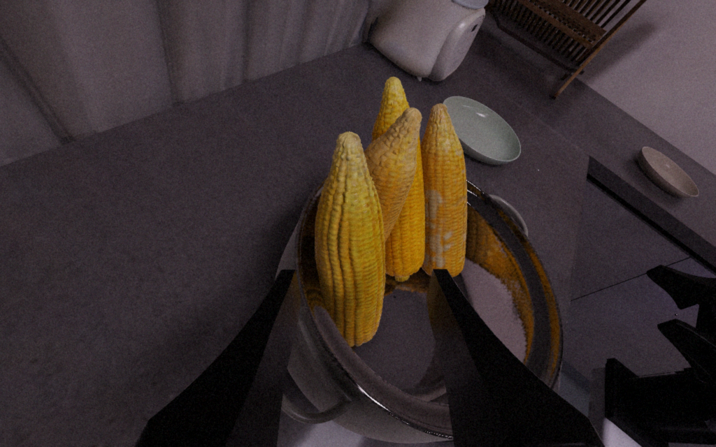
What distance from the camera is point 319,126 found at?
0.501 meters

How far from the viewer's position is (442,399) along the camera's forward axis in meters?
0.261

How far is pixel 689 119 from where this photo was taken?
3.606 feet

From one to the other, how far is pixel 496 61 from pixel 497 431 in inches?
45.51

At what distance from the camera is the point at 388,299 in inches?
12.36

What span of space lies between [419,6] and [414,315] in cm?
59.4

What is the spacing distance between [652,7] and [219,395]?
1.582 m

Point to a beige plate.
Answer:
[684, 188]

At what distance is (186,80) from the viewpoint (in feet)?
1.342

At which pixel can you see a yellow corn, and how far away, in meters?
(360, 281), 0.204 meters

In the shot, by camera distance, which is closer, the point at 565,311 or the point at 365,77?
the point at 565,311

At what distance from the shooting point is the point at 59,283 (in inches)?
10.41

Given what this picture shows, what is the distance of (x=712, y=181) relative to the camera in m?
1.088

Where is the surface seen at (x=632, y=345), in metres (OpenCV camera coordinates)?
(1.010, 0.449, 1.092)

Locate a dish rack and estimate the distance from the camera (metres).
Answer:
(505,19), 1.091 metres

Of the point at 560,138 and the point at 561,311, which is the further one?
the point at 560,138

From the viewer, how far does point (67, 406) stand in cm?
22.6

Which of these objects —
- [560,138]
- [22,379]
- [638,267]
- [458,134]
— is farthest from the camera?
[638,267]

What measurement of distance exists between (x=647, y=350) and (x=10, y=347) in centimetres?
160.0

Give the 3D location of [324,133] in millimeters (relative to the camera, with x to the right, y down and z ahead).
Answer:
(-55, -151, 495)
